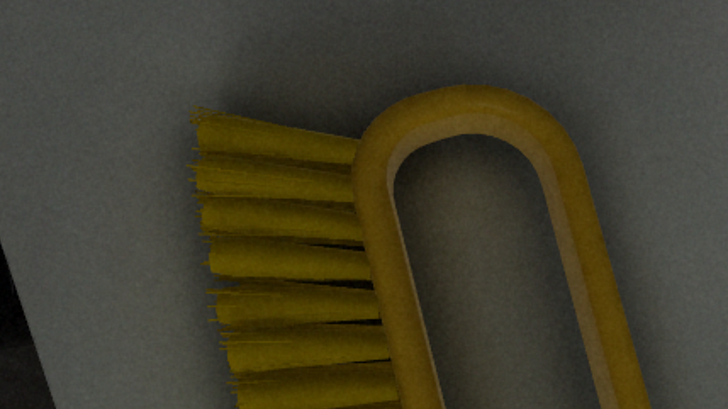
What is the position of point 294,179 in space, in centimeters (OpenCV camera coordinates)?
(-1.3, -0.5, 13.2)

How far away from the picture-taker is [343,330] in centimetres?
13.0

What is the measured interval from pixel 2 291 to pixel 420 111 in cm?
24.2

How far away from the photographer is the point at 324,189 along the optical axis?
13.1 centimetres

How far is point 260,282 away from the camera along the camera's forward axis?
14.3cm

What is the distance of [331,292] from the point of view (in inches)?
5.13

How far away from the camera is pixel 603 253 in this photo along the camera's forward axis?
126 mm

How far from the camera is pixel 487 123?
139 mm

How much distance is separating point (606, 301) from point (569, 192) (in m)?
0.019

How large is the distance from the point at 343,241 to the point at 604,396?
53 millimetres

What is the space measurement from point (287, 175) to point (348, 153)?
0.012 m

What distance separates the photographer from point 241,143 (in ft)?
0.442

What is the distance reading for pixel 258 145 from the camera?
0.134 m

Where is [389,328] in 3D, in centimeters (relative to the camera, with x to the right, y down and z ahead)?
(0.4, 2.1, 12.6)

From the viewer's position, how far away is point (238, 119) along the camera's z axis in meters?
0.137

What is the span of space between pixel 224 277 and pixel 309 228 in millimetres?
19

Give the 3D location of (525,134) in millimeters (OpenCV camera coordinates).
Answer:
(29, -13, 135)
